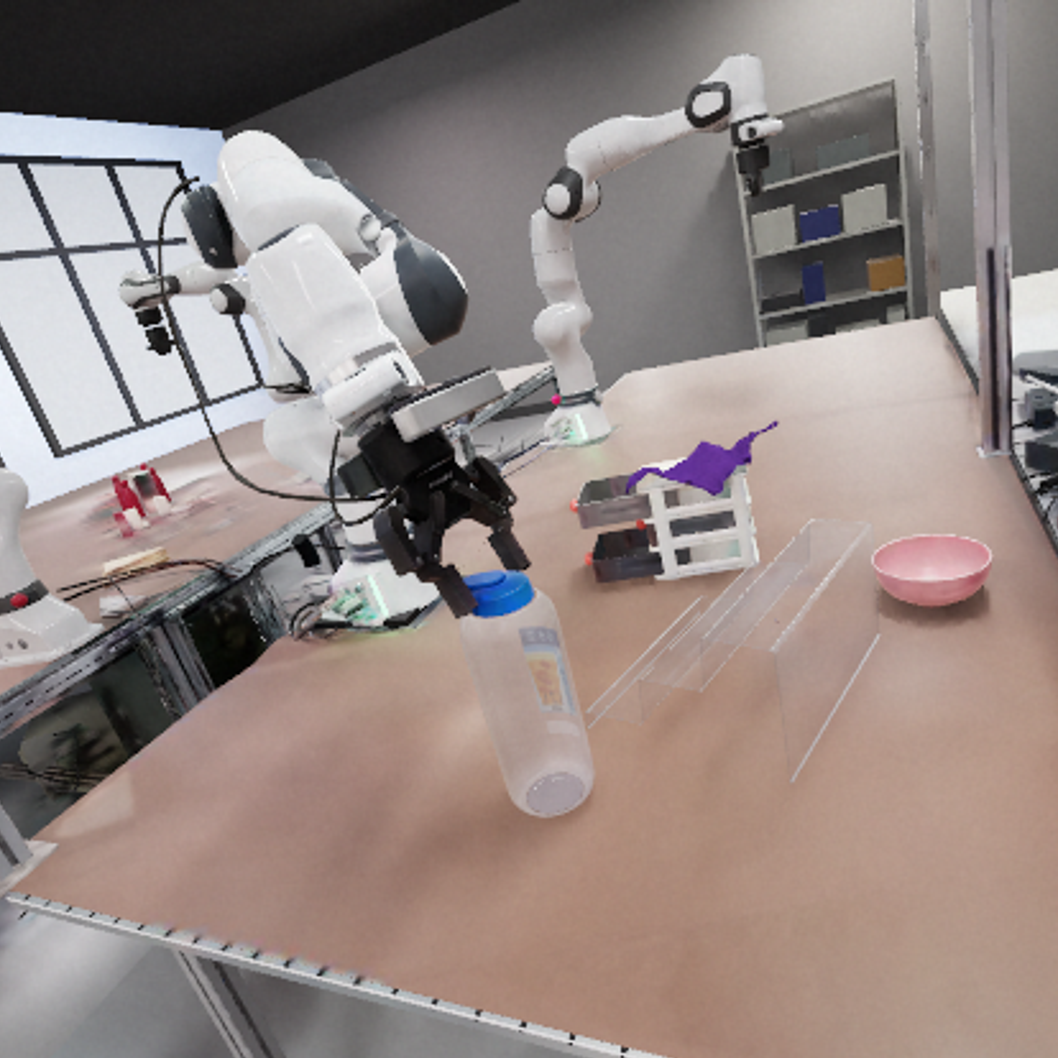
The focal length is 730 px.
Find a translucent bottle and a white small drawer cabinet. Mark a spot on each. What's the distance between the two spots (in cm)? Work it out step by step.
Translucent bottle: at (548, 706), depth ≈ 67.7 cm
White small drawer cabinet: at (709, 535), depth ≈ 112.7 cm
Offset across the image ≈ 30.1 cm
Depth offset = 112.7 − 67.7 = 45.0 cm
Total distance = √(offset across the image² + depth offset²) = √(30.1² + 45.0²) = 54.1 cm
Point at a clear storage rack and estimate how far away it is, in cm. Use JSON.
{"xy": [803, 635], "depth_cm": 69.3}
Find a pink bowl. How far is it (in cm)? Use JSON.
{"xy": [934, 563], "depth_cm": 96.8}
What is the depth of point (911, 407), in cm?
169.5
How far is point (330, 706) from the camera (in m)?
1.05
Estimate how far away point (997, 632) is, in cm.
83.5
